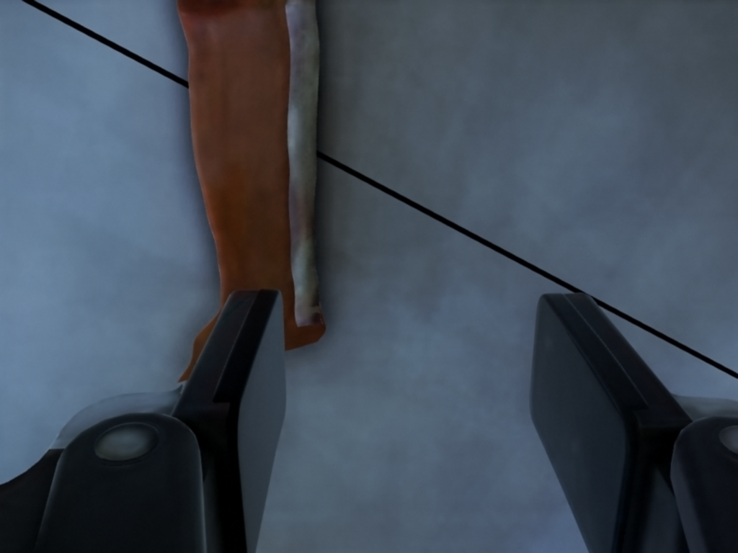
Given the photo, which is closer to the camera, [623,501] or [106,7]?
[623,501]

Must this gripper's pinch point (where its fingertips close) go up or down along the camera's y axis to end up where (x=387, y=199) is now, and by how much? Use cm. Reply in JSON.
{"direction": "up", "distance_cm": 2.9}

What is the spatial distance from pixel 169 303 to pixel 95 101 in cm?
4.8

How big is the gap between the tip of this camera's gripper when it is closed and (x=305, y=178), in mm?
50

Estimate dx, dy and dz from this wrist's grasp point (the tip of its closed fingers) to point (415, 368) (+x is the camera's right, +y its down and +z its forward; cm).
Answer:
(0.5, 1.1, 6.0)

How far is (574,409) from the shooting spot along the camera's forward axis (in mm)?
84

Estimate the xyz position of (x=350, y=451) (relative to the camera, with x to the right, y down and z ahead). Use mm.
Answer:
(-5, 45, 174)

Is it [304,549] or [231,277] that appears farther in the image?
[304,549]

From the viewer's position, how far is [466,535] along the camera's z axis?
0.601ft

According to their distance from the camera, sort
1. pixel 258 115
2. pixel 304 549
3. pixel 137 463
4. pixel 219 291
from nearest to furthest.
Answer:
pixel 137 463, pixel 258 115, pixel 219 291, pixel 304 549

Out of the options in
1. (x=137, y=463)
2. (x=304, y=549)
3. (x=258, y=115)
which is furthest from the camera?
(x=304, y=549)

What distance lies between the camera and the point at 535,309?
0.160 m

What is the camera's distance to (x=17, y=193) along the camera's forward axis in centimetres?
15.1

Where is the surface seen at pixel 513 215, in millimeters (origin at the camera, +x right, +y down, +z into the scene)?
(33, -14, 152)

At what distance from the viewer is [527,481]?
0.177 metres

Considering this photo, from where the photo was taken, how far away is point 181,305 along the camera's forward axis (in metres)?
0.160

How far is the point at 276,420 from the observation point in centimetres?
9.6

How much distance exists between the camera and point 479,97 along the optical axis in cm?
14.3

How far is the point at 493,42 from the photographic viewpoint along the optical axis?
0.139 meters

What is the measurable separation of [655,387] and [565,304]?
0.074 ft

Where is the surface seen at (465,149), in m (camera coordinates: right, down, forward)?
(0.021, -0.028, 0.146)

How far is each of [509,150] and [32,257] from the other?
112 mm

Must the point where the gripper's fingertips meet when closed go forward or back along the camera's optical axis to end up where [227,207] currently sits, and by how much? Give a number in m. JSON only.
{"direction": "forward", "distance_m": 0.036}

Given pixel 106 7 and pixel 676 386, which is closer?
pixel 106 7

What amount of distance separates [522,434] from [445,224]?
0.060m

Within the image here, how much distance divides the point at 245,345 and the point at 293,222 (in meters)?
0.067

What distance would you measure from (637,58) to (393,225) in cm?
6.2
